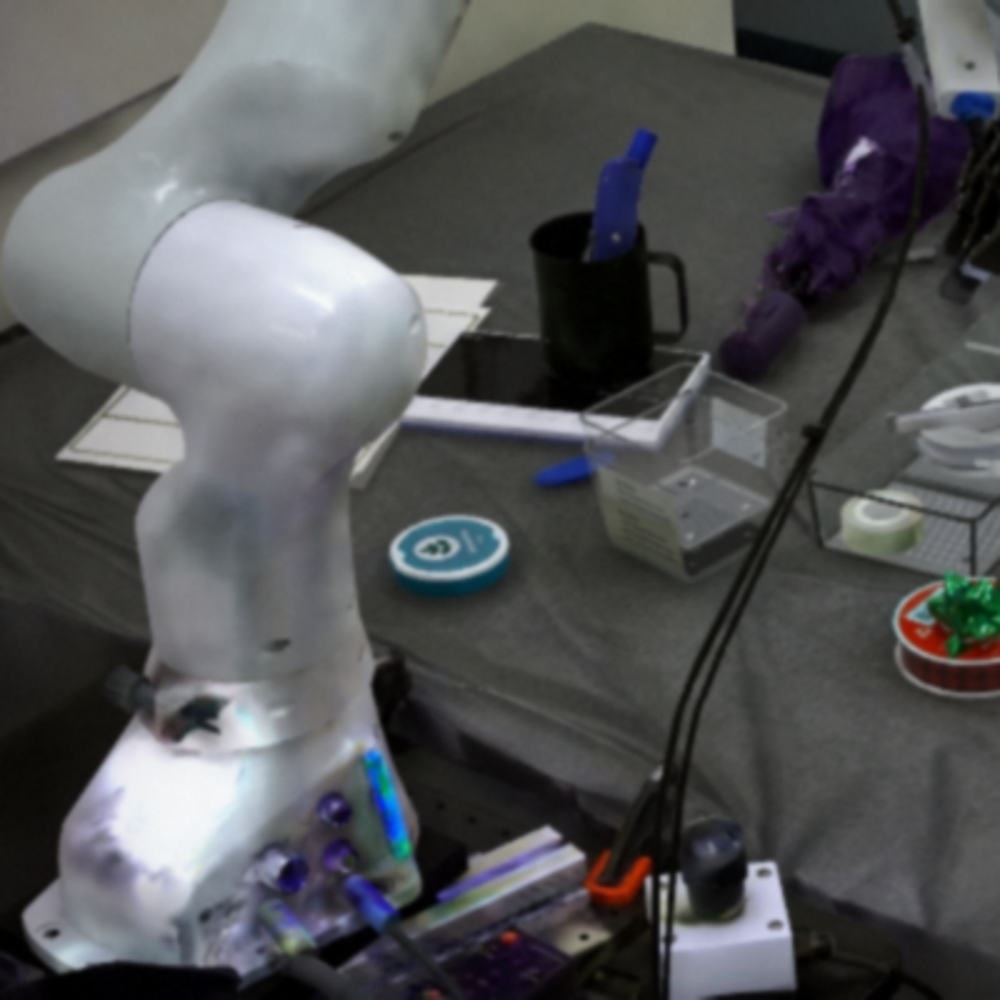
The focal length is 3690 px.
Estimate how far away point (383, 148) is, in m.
1.878
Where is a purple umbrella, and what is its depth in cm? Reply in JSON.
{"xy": [853, 111], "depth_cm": 281.6}
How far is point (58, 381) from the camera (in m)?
2.681
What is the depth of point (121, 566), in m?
2.432
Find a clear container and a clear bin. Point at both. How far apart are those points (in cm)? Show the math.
Clear container: pixel (711, 421), depth ≈ 243.3 cm
Clear bin: pixel (703, 543), depth ≈ 236.6 cm
Difference across the image ≈ 8.0 cm
Depth difference = 243.3 - 236.6 = 6.7 cm
Straight-line distance = √(difference across the image² + depth difference²) = √(8.0² + 6.7²) = 10.4 cm
